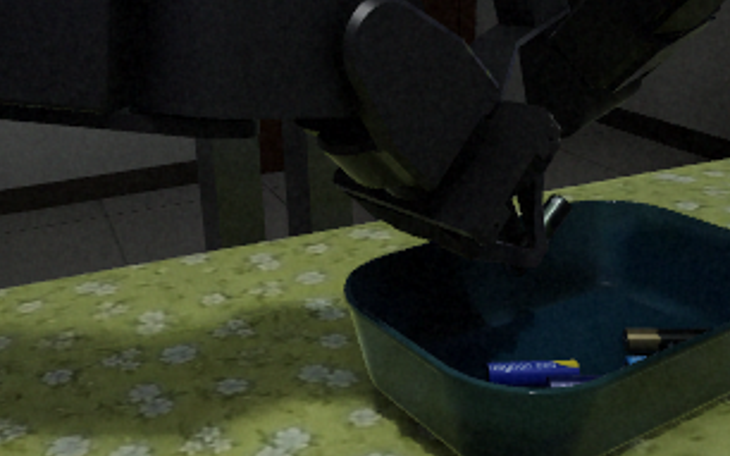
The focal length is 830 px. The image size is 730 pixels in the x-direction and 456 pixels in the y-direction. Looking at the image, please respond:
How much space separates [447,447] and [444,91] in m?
0.188

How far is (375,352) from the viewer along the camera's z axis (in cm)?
44.2

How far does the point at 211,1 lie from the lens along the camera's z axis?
0.275 metres

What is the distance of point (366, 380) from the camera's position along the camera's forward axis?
485mm

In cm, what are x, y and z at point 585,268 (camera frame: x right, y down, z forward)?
(14.9, 2.7, 58.3)

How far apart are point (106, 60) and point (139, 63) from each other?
0.041 ft

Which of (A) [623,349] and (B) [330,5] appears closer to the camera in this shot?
(B) [330,5]

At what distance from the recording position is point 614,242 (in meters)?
0.579

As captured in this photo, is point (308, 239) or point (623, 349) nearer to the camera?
point (623, 349)

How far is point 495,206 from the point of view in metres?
0.354

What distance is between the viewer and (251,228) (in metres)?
0.807

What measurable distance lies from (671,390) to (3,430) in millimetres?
345

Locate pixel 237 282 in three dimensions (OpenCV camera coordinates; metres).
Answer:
(-0.095, 0.040, 0.609)

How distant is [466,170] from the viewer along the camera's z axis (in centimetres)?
37.2

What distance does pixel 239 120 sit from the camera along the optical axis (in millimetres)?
301

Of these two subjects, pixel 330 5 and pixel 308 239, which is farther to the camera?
pixel 308 239

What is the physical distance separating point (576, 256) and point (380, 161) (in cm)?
27.4
